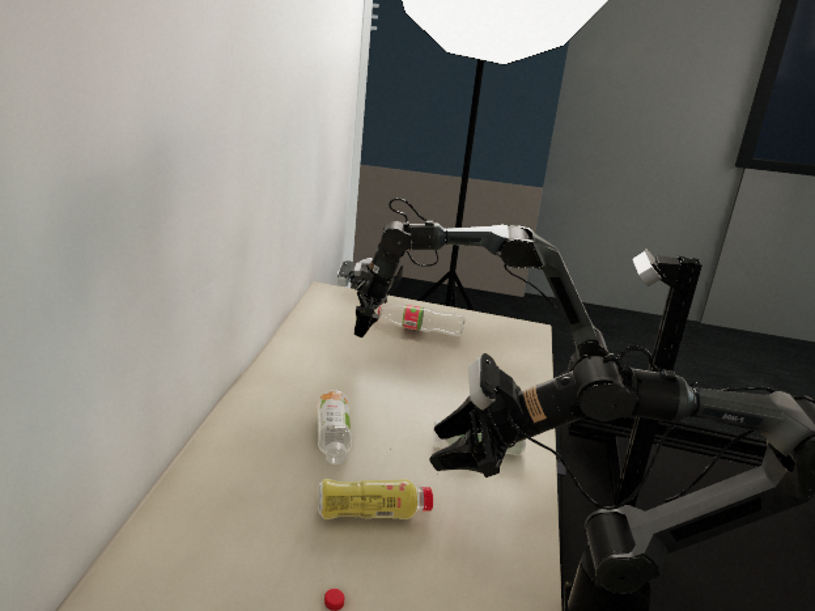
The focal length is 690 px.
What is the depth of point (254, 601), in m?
1.007
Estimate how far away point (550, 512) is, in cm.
121.2
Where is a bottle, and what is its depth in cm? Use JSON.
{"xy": [340, 428], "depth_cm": 130.4}
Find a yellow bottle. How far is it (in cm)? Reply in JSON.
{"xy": [381, 492], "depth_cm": 115.0}
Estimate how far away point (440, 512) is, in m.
1.197
